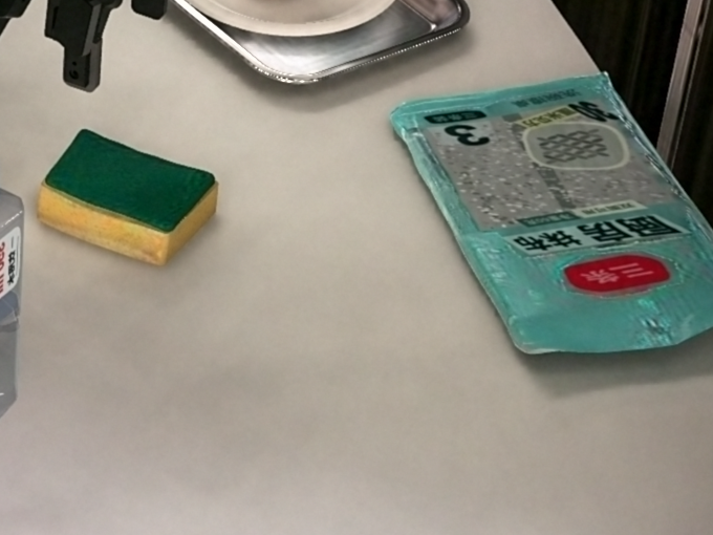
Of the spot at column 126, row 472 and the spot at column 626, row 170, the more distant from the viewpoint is the spot at column 626, row 170.
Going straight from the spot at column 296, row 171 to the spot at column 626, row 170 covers 0.2 m.
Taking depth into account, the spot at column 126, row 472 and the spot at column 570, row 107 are 0.5 m apart.
